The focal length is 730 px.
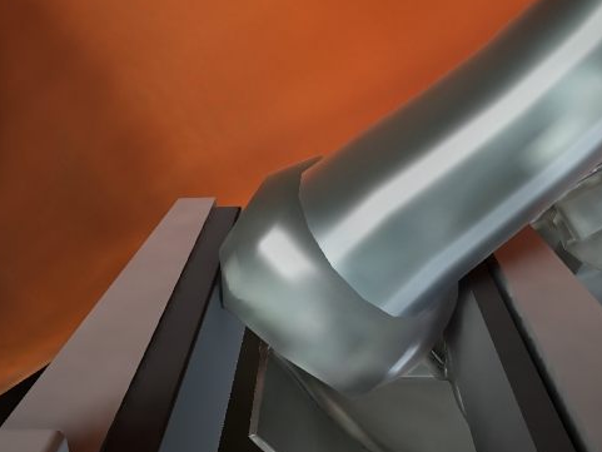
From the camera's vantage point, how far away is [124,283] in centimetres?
6.0

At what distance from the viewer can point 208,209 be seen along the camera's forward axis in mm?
76

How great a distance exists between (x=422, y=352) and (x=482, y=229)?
0.016 m

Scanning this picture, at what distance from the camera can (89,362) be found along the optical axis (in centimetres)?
4.9

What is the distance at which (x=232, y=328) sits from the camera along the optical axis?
0.225 feet

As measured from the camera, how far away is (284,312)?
5.8 centimetres

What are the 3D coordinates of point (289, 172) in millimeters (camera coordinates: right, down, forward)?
(-1, -5, 62)

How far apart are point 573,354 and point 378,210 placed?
15mm

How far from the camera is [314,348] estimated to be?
2.33 inches

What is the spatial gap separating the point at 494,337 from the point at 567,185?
0.011 metres

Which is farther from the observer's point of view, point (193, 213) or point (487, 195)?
point (193, 213)

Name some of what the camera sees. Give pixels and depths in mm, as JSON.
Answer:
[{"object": "grey wrench", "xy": [376, 254], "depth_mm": 50}]

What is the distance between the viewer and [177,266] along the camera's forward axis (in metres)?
0.063

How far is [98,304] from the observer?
0.056m

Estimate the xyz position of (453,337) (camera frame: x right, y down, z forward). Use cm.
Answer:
(1.4, 1.0, 6.8)

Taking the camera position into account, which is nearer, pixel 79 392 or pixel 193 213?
pixel 79 392

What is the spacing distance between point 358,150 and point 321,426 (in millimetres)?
218
